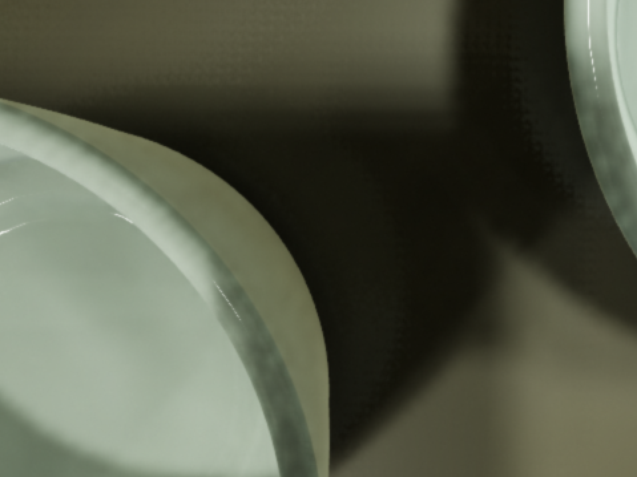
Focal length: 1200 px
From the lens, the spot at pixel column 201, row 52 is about 184 mm away.
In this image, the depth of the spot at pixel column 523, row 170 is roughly 180 mm.
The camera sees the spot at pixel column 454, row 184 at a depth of 181 mm.
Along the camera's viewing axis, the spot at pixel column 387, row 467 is 189 mm out.
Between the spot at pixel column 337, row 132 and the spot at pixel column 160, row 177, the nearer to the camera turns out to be the spot at pixel column 160, row 177.
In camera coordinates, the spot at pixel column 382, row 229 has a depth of 184 mm.
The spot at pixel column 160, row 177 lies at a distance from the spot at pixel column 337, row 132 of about 61 mm.
